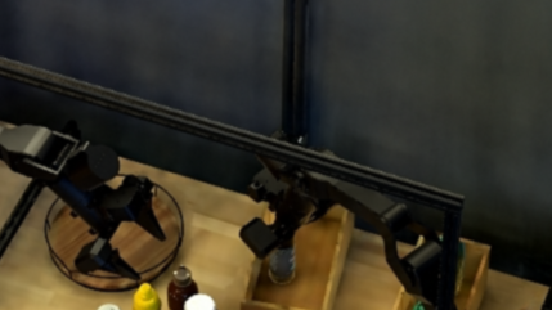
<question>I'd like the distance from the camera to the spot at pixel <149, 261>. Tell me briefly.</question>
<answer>422 cm, roughly.</answer>
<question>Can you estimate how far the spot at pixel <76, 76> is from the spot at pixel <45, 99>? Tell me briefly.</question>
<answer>roughly 11 cm</answer>
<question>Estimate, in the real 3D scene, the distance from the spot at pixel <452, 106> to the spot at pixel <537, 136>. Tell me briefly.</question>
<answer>About 16 cm apart.</answer>
